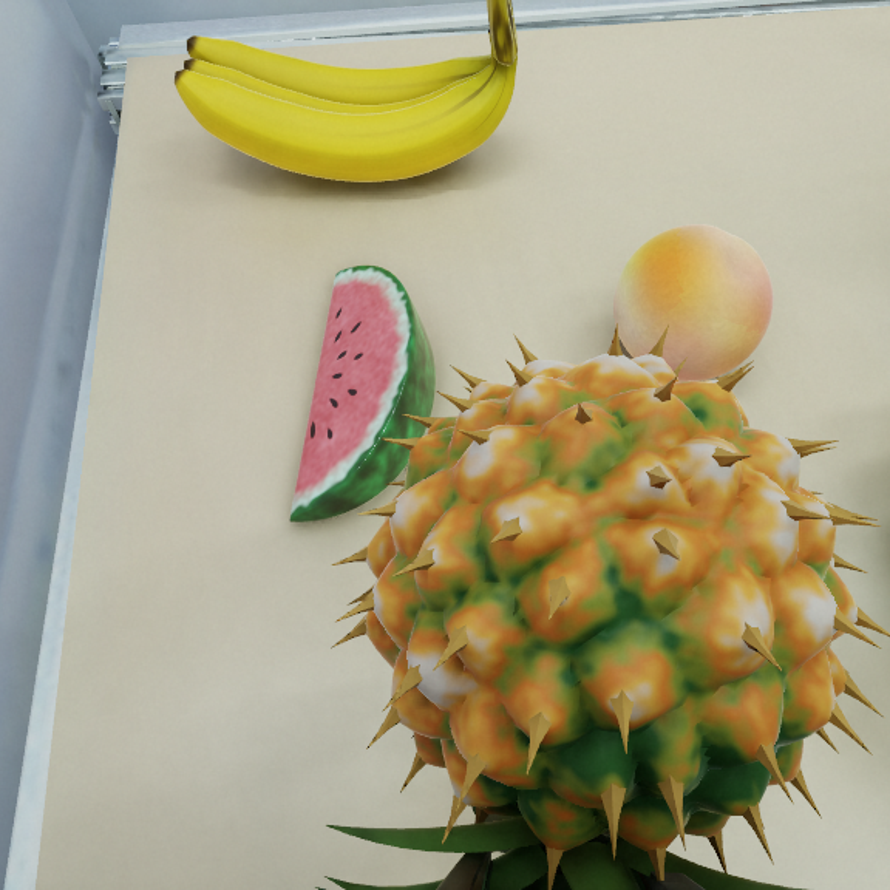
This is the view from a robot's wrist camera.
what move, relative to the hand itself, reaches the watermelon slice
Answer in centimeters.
left 7.7, up 2.4, forward 21.4

